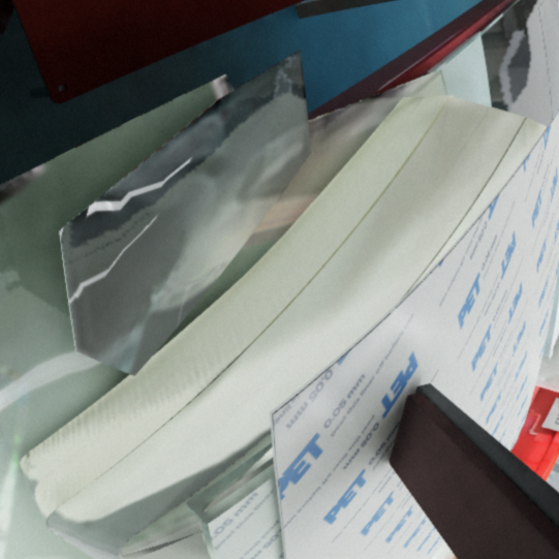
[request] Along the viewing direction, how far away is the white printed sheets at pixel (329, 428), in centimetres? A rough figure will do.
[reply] 8 cm
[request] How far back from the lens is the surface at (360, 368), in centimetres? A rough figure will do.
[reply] 8 cm
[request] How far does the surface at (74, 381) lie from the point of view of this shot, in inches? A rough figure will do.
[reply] 5 in
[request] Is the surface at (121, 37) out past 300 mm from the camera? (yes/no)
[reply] yes
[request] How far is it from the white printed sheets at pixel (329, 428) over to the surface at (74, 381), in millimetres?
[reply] 73 mm
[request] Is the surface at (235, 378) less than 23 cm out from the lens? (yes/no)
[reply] yes
